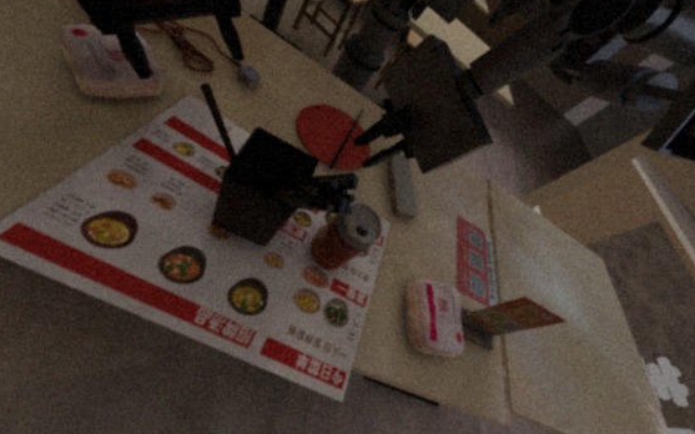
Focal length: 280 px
How much extra depth does point (94, 287) have over the chopstick @ (216, 119)?
Answer:
approx. 2.5 in
How much extra depth does the red cable @ (248, 77) have over the drink can @ (335, 245)?
Answer:
approx. 5.4 in
How much extra depth does point (594, 303) have over the pink white tissue pack @ (438, 303)?
Answer:
approx. 13.7 in
How much extra depth does point (401, 283) have over point (241, 298)?
Answer:
approx. 5.1 in
How much extra depth does point (614, 342) have over the menu stand card @ (486, 319)?
Answer:
approx. 10.6 in
Looking at this photo, what's the depth of point (382, 291)?
Answer:
approx. 19.6 in
Estimate the distance between the camera and point (216, 165).
Answer:
approx. 17.8 in
